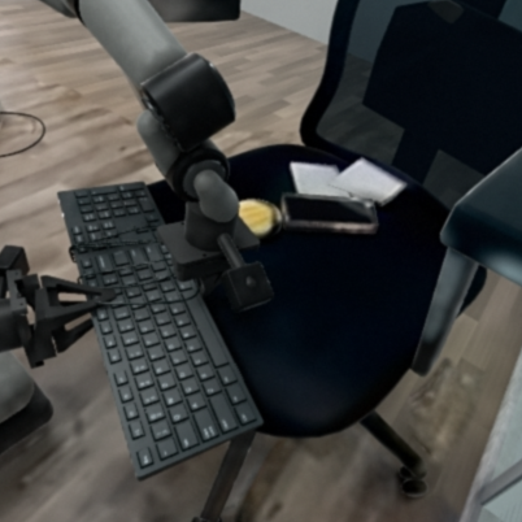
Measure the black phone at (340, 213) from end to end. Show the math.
True span ≈ 16.1 cm
Edge pixels: (281, 211), (376, 215)
Span in the image = √((376 − 281)² + (215 − 211)²) = 95 px
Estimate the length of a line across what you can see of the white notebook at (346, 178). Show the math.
True span ≈ 21.2 cm
Edge pixels: (289, 169), (404, 187)
Span in the image = √((404 − 289)² + (187 − 169)²) = 116 px
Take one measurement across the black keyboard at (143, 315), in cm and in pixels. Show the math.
True span ≈ 12.5 cm
Edge pixels: (97, 337), (199, 290)
Span in the image = √((199 − 97)² + (337 − 290)²) = 112 px
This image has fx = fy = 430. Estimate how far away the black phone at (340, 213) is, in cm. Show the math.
Depth = focal length × true span / span in the image = 430 × 16.1 / 95 = 72.9 cm
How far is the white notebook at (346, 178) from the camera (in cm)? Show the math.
Depth = focal length × true span / span in the image = 430 × 21.2 / 116 = 78.6 cm
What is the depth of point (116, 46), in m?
0.372
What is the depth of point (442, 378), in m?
1.085
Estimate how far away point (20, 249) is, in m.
0.521
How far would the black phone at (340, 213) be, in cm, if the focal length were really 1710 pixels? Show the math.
Depth = focal length × true span / span in the image = 1710 × 16.1 / 95 = 289.8 cm
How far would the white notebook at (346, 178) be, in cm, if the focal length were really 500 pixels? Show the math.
Depth = focal length × true span / span in the image = 500 × 21.2 / 116 = 91.4 cm
